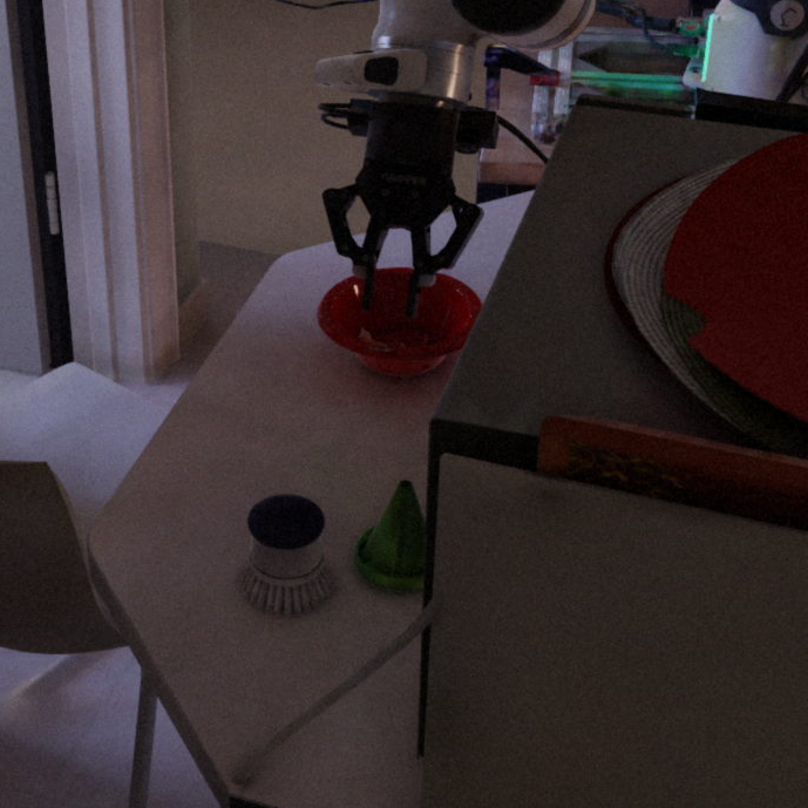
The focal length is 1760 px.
Question: how long the scrub brush at (279, 524) is?
Answer: Roughly 0.09 meters.

Question: What's the minimum gripper opening that fits around the scrub brush at (279, 524)?
Answer: Roughly 0.06 meters.

Question: which is nearer, the light grey placemat at (643, 269) or the scrub brush at (279, 524)
Answer: The light grey placemat.

